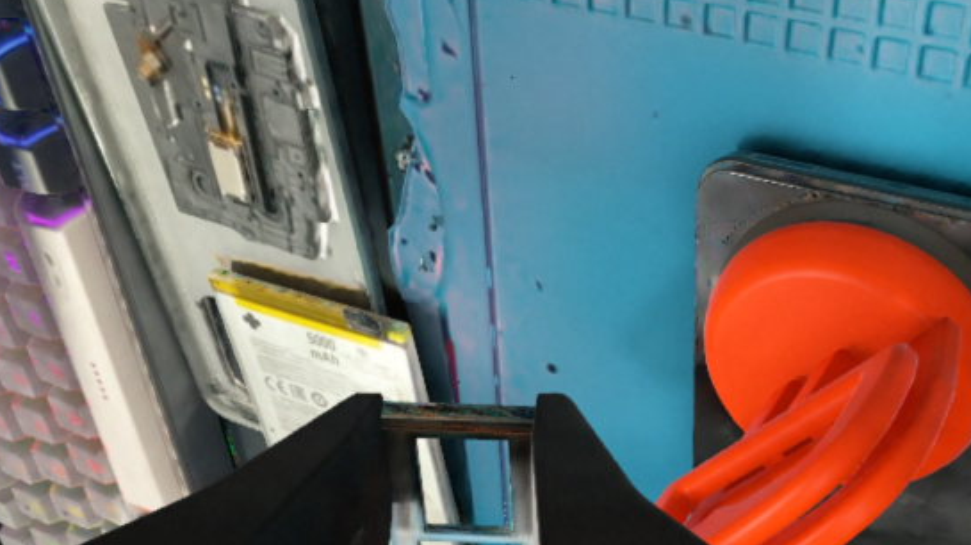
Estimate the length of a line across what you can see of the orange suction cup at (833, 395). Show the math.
True span ≈ 5.2 cm
Edges: (709, 304), (935, 470)
Span in the image = sqrt((935 - 709)^2 + (470 - 304)^2) = 280 px
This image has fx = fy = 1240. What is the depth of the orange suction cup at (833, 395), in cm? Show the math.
Distance from the camera = focal length * true span / span in the image = 1240 * 5.2 / 280 = 23.0 cm
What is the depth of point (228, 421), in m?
0.397
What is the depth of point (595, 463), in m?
0.096
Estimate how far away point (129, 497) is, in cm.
39.2
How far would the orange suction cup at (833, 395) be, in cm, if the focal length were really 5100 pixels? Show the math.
Distance from the camera = focal length * true span / span in the image = 5100 * 5.2 / 280 = 94.7 cm
